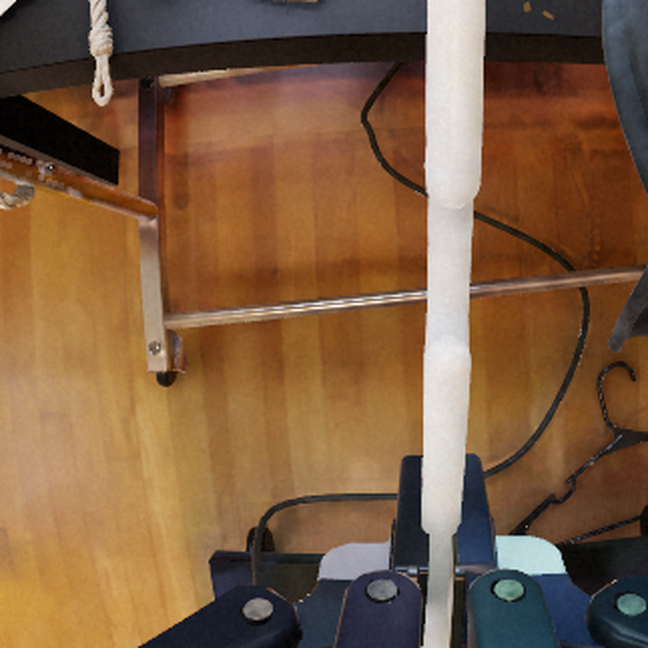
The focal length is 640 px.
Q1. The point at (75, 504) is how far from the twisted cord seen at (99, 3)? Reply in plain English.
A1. The 3D distance between the twisted cord seen at (99, 3) and the point at (75, 504) comes to 0.733 m.

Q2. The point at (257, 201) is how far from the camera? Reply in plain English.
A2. The point at (257, 201) has a depth from the camera of 0.823 m.

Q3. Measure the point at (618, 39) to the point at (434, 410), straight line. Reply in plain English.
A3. The distance from the point at (618, 39) to the point at (434, 410) is 0.068 m.

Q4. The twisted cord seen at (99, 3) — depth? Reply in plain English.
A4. Seen from the camera, the twisted cord seen at (99, 3) lies at a depth of 0.363 m.

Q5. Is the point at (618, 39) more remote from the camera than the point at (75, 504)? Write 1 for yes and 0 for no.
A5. 0

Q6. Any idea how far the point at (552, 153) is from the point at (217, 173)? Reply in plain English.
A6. The real-world distance between the point at (552, 153) and the point at (217, 173) is approximately 0.444 m.

